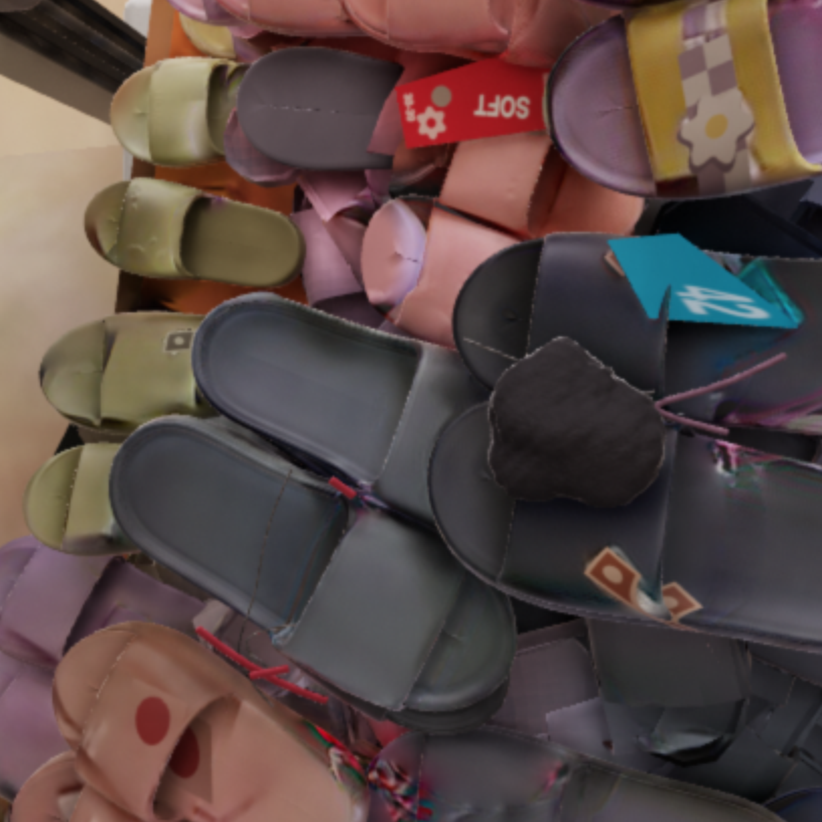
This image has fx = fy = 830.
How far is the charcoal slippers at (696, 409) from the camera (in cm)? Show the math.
Physical span: about 20.0 cm
Endpoints: (663, 628), (721, 254)
Span in pixels = sqrt((721 - 663)^2 + (628 - 254)^2) = 378 px
Depth = focal length * physical span / span in pixels = 830 * 20.0 / 378 = 43.9 cm
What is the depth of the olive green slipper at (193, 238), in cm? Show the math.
Physical span: about 8.1 cm
Endpoints: (189, 279), (200, 189)
Span in pixels = sqrt((200 - 189)^2 + (279 - 189)^2) = 91 px
Depth = focal length * physical span / span in pixels = 830 * 8.1 / 91 = 73.9 cm
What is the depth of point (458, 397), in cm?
50.4
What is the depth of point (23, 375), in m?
1.667
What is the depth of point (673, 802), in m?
0.528
